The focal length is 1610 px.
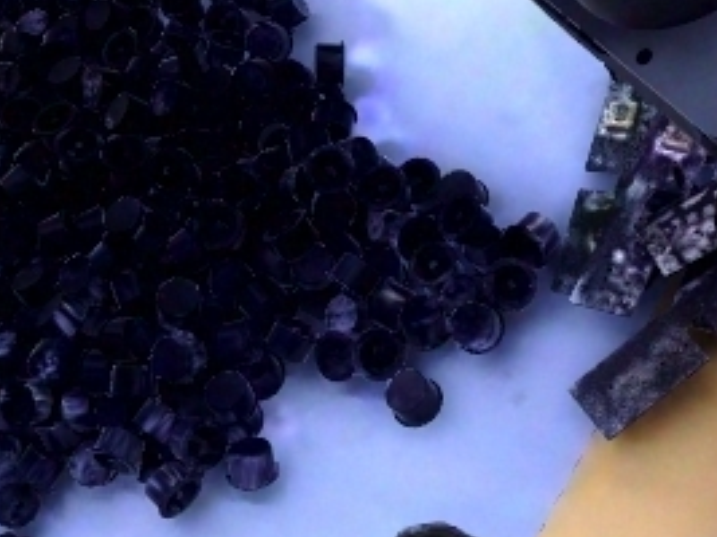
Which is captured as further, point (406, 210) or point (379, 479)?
point (406, 210)

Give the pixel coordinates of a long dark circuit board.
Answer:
(653, 353)

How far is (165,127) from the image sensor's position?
0.692 meters

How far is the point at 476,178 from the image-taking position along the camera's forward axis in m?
0.651

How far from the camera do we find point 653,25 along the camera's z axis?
1.128 ft

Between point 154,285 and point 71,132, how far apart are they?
0.266 feet

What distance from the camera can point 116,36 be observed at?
0.737 metres

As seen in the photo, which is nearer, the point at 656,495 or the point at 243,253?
the point at 656,495

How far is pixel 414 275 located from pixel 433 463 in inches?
2.98

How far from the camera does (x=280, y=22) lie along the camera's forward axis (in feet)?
2.353

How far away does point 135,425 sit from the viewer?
0.639m

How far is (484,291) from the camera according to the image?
1.983ft

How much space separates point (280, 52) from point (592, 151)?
6.24 inches

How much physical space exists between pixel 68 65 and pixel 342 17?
124mm

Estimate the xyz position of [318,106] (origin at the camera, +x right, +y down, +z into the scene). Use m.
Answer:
(-0.017, -0.068, 0.670)

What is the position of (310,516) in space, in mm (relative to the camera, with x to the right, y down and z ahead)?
(-18, 93, 608)

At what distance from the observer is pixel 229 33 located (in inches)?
28.74

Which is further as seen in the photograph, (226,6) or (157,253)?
(226,6)
